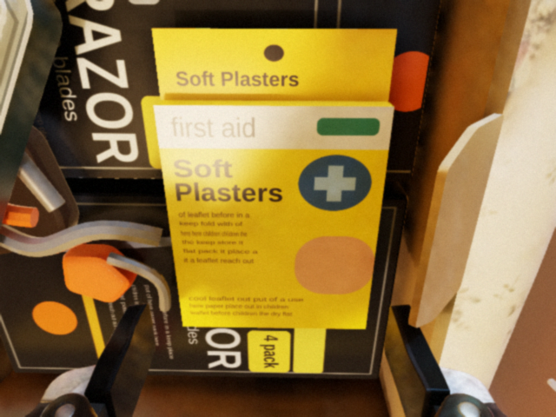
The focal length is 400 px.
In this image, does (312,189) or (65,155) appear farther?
(65,155)

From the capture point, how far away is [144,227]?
0.157 meters

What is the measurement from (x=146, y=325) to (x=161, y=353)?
0.270 ft

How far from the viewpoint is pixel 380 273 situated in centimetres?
18.3

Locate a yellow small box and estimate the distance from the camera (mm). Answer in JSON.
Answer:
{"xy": [272, 102], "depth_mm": 130}

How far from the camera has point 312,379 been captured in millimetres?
233

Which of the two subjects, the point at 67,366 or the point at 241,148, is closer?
the point at 241,148

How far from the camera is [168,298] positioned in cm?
17.2

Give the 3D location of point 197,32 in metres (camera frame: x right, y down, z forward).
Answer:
(-0.025, -0.055, 0.124)

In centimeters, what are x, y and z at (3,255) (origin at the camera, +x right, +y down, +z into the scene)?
(-12.6, 2.2, 18.3)

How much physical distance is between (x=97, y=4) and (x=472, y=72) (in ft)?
0.414

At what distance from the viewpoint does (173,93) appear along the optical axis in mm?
133

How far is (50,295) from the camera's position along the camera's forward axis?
19.2 centimetres

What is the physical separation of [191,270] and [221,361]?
0.080 metres

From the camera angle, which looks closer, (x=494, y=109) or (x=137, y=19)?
(x=494, y=109)

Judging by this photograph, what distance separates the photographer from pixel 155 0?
0.445 ft

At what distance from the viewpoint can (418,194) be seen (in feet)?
0.562

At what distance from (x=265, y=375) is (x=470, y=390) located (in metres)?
0.127
